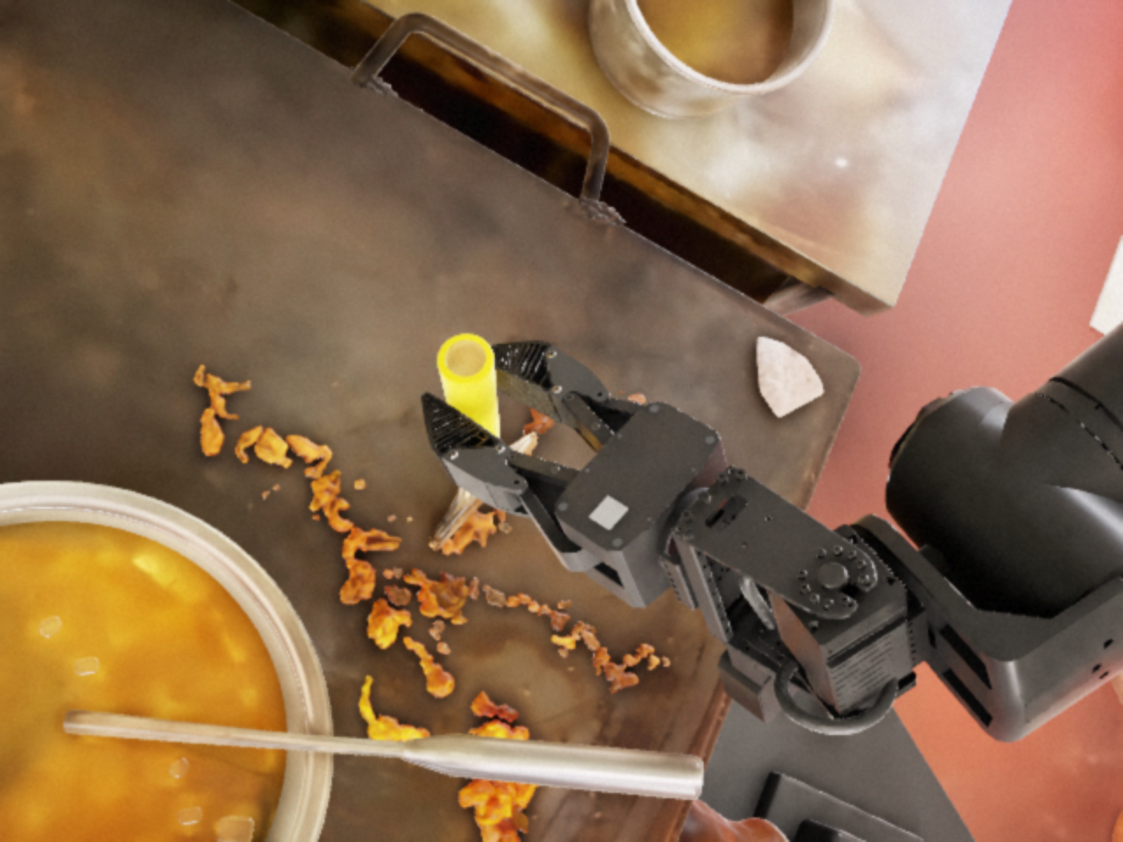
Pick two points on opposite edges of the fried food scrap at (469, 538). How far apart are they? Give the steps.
Actual span ~ 3.7 cm
Opposite edges: (456, 553), (494, 512)
Span in pixels = sqrt((494 - 456)**2 + (553 - 512)**2) = 56 px
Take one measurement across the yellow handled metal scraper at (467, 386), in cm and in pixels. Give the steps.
Actual span ~ 2.7 cm
Opposite edges: (444, 388), (496, 384)
Span in pixels = sqrt((496 - 444)**2 + (388 - 384)**2) = 52 px
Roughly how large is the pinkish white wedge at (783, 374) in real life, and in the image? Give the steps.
Actual span ~ 5.7 cm
Opposite edges: (763, 337), (801, 406)
Span in pixels = sqrt((801 - 763)**2 + (406 - 337)**2) = 79 px
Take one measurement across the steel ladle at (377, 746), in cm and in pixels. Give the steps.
Actual span ~ 33.4 cm
Opposite edges: (65, 717), (701, 778)
Span in pixels = sqrt((701 - 65)**2 + (778 - 717)**2) = 639 px
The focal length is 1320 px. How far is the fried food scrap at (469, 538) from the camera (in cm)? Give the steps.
Distance = focal length * actual span / span in pixels = 1320 * 3.7 / 56 = 87.2 cm
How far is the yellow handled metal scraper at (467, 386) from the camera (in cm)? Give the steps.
Distance = focal length * actual span / span in pixels = 1320 * 2.7 / 52 = 68.5 cm
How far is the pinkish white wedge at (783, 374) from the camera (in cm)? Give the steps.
Distance = focal length * actual span / span in pixels = 1320 * 5.7 / 79 = 95.2 cm
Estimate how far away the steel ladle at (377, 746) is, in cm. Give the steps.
Distance = focal length * actual span / span in pixels = 1320 * 33.4 / 639 = 69.0 cm
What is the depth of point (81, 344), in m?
0.79
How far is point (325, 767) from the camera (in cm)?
69.8
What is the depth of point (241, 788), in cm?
72.1
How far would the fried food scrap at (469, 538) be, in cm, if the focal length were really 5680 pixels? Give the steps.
Distance = focal length * actual span / span in pixels = 5680 * 3.7 / 56 = 375.3 cm
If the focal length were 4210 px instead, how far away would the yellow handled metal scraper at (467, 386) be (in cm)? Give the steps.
Distance = focal length * actual span / span in pixels = 4210 * 2.7 / 52 = 218.6 cm
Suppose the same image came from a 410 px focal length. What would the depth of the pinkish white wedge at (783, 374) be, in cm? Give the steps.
Distance = focal length * actual span / span in pixels = 410 * 5.7 / 79 = 29.6 cm
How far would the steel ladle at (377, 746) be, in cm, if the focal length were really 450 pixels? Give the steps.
Distance = focal length * actual span / span in pixels = 450 * 33.4 / 639 = 23.5 cm
